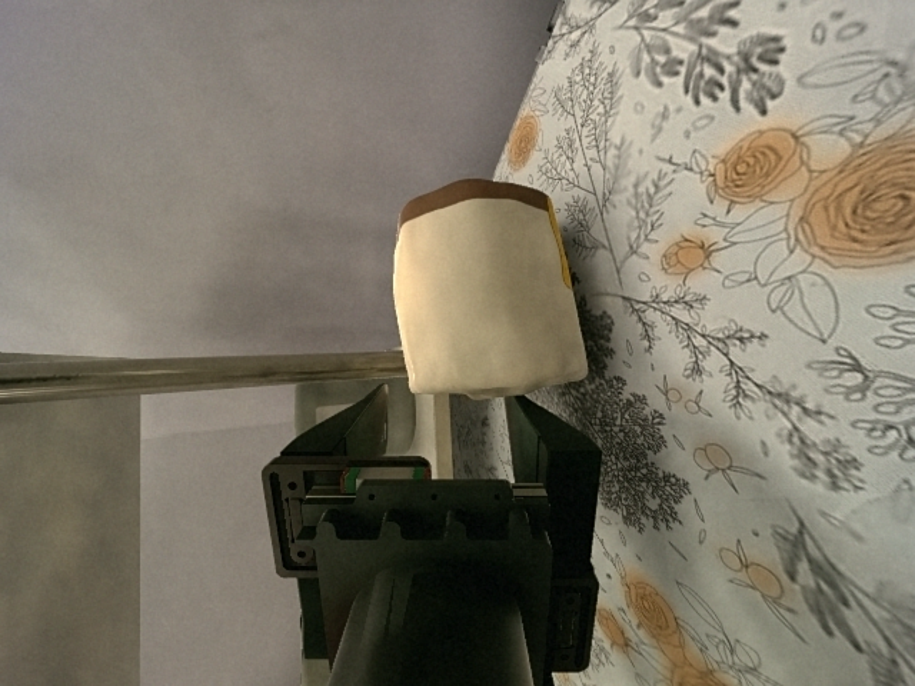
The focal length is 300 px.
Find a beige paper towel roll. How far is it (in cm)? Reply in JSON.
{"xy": [492, 243], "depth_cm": 15.4}
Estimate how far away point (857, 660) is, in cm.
10.3
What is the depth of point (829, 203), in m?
0.106
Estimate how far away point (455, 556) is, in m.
0.097
